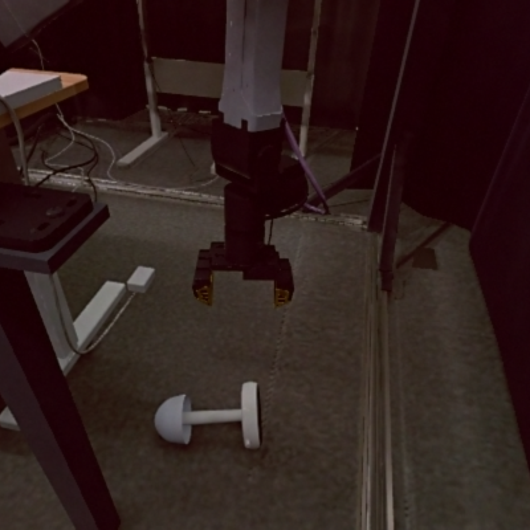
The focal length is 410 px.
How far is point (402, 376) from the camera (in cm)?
94.0
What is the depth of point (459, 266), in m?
1.300
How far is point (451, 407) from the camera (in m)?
0.880
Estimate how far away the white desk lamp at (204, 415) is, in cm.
78.9
